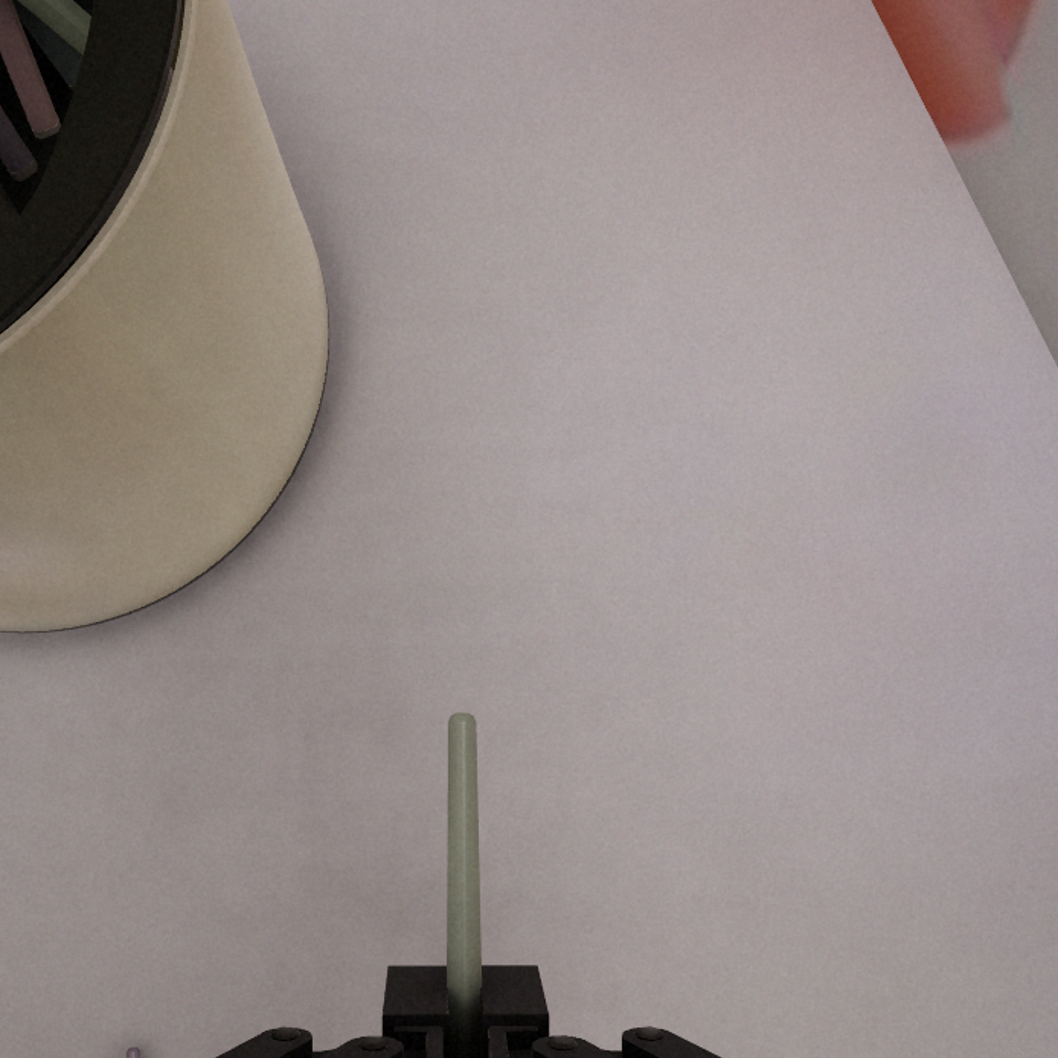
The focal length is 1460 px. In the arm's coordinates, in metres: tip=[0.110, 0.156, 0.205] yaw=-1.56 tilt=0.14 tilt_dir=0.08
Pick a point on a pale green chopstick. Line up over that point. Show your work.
Pale green chopstick: pixel (72, 22)
Going straight down, the gripper lands at: (457, 886)
Error right in the picture ≈ -0.081 m
Error up in the picture ≈ 0.185 m
Picture right, in the arm's axes = (cos(yaw), sin(yaw)) = (cos(-1.56), sin(-1.56)) = (0.011, -1.000)
Picture up, in the arm's axes = (-sin(yaw), cos(yaw)) = (1.000, 0.011)
Move = error right · picture right + error up · picture up = -0.081 · (0.011, -1.000) + 0.185 · (1.000, 0.011) = (0.184, 0.083) m
Target = tip + move = (0.110, 0.156) + (0.184, 0.083) = (0.294, 0.239) m
Length of the move = √(0.184² + 0.083²) = 0.202 m
Lined up before the move (within 0.02 m)? 0.202 ≥ 0.02, so no
